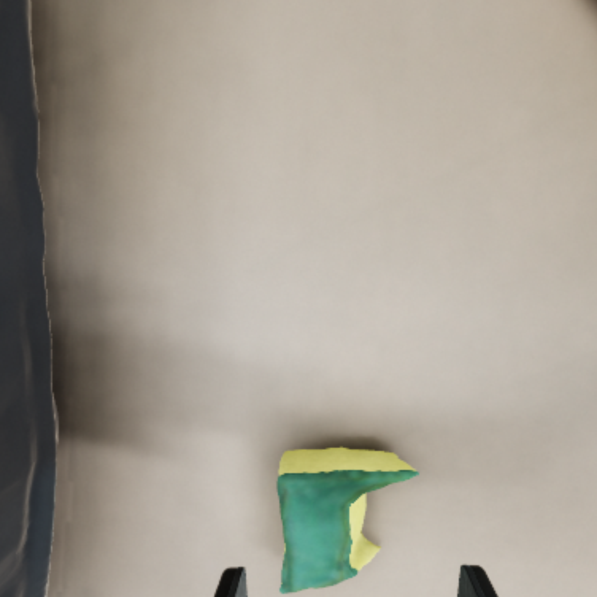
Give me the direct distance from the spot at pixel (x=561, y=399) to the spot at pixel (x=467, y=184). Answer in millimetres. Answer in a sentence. The 3D distance between the spot at pixel (x=561, y=399) and the spot at pixel (x=467, y=184) comes to 108 millimetres.
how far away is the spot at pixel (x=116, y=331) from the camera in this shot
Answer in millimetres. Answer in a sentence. The spot at pixel (x=116, y=331) appears at a camera distance of 153 millimetres.
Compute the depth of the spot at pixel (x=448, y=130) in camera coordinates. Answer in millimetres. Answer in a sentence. As far as I can tell, the spot at pixel (x=448, y=130) is 136 millimetres from the camera.
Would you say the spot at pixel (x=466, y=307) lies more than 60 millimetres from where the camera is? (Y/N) Y
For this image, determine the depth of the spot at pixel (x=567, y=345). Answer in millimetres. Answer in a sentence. The spot at pixel (x=567, y=345) is at a depth of 135 millimetres.
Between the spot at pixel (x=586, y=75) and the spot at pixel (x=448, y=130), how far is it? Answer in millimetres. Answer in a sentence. The estimated distance from the spot at pixel (x=586, y=75) to the spot at pixel (x=448, y=130) is 55 millimetres.
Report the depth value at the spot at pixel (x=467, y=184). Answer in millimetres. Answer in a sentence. The distance between the lens and the spot at pixel (x=467, y=184) is 136 millimetres.
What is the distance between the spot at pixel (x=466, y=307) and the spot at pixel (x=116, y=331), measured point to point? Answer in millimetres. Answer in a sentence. Taking depth into account, the spot at pixel (x=466, y=307) and the spot at pixel (x=116, y=331) are 155 millimetres apart.
